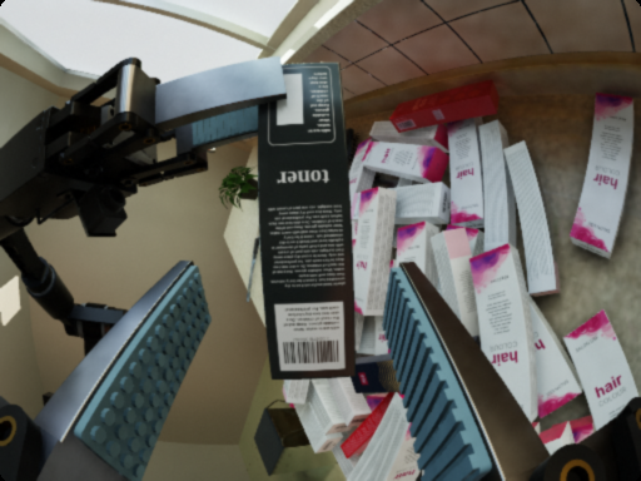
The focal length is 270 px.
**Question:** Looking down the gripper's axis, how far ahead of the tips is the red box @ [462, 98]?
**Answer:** 25.0 cm

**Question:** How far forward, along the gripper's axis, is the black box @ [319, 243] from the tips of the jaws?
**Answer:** 3.6 cm

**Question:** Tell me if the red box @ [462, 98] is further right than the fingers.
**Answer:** yes

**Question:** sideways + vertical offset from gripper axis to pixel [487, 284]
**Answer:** right: 16.2 cm and down: 7.5 cm

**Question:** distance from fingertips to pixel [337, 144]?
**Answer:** 6.9 cm

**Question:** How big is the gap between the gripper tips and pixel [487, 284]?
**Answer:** 21.2 cm

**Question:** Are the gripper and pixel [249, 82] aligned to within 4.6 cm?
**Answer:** no

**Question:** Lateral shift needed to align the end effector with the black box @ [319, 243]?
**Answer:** right: 0.8 cm

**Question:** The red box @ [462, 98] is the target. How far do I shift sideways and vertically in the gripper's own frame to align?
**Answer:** right: 18.3 cm and up: 10.3 cm

